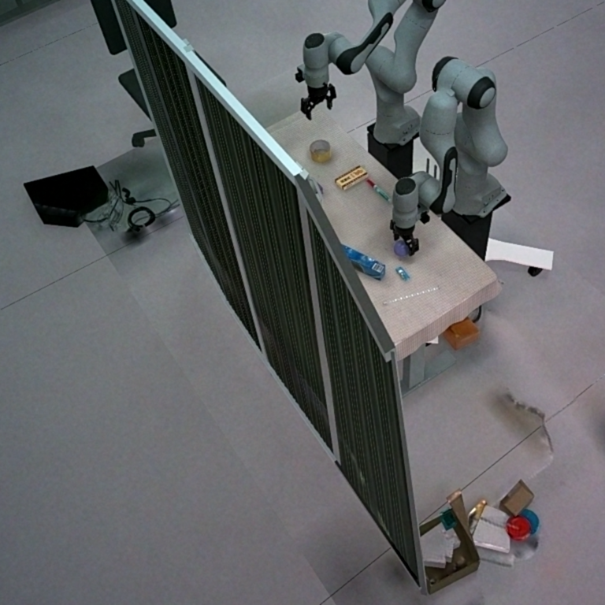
- how far is the point at <339, 45> from the red short cylinder at <515, 526> in real life
In m, please. Digits only.
= 1.90
- Measure the straight-line distance from the black box at <90, 199> to the white box at <491, 532>. In m, please. Digits only.
= 2.62
- Can you tell if the black box at <90, 199> is closer to the camera than the small carton at <510, 506>?
= No.
- Tell me: the white box at <491, 532> or the point at <451, 79>, which is nearer the camera?
= point at <451, 79>
- What is the depth value of the red short cylinder at <515, 526>, in m? Digits only.
= 2.90
- Straight-line distance, the small carton at <510, 506> to the point at <424, 527>, in m? Digits only.
= 0.34
- Can you tell how far the point at <347, 183> is from the camera, in m? Digits only.
= 3.07
- whether the point at <484, 234> is farther from the viewer than the point at <339, 45>
= Yes.
